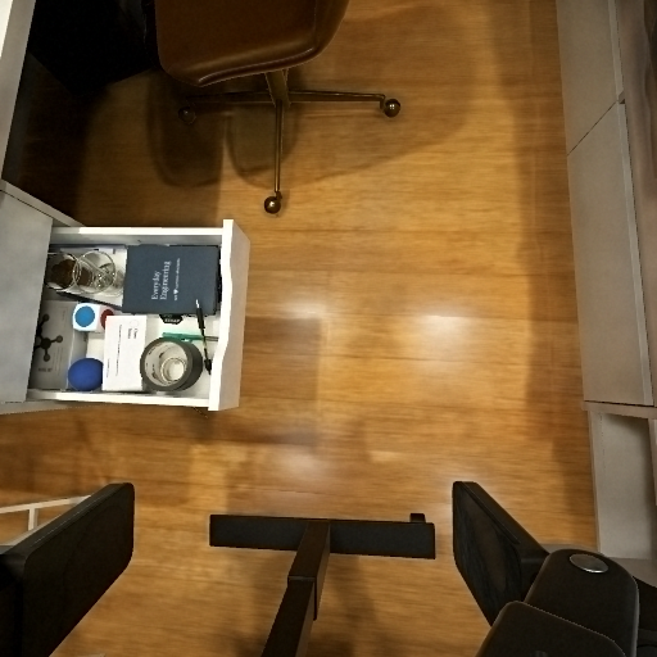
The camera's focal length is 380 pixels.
the grey tape roll @ (194, 368)/the spot at (136, 166) farther from lens - The spot at (136, 166).
camera depth of the brown chair @ (199, 42) - 85.3 cm.
measured distance the grey tape roll @ (194, 368) to the brown chair @ (199, 42) - 73.9 cm.
the spot at (538, 413) camera distance - 111.9 cm.
the spot at (248, 406) depth - 120.1 cm.
depth of the spot at (100, 433) - 123.3 cm.
real distance the spot at (416, 162) to the spot at (248, 406) - 97.3 cm.
z offset the spot at (416, 162) from the spot at (23, 597) - 119.9 cm.
